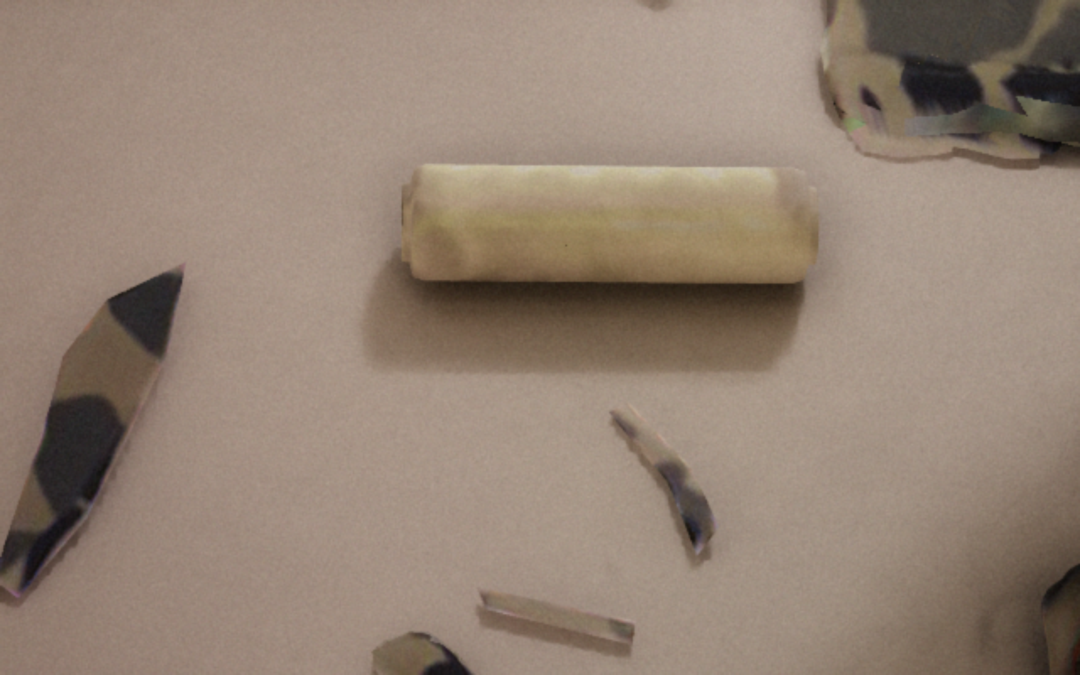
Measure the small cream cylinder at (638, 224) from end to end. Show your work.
Physical span ~ 5.8 cm
Endpoints: (401, 222), (818, 226)
Span in pixels = sqrt((818 - 401)**2 + (226 - 222)**2) = 417 px
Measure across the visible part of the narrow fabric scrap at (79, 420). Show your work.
Physical span ~ 1.2 cm
Endpoints: (50, 406), (124, 442)
Span in pixels = sqrt((124 - 50)**2 + (442 - 406)**2) = 82 px
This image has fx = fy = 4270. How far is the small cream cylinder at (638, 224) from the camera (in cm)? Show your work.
Depth = focal length * physical span / span in pixels = 4270 * 5.8 / 417 = 59.4 cm
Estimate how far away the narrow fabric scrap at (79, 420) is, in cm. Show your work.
Depth = focal length * physical span / span in pixels = 4270 * 1.2 / 82 = 62.5 cm
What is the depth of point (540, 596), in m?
0.57
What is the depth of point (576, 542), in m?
0.57
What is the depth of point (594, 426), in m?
0.59
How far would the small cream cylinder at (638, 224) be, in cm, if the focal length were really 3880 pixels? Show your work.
Depth = focal length * physical span / span in pixels = 3880 * 5.8 / 417 = 54.0 cm
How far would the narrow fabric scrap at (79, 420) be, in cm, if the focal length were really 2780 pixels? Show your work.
Depth = focal length * physical span / span in pixels = 2780 * 1.2 / 82 = 40.7 cm
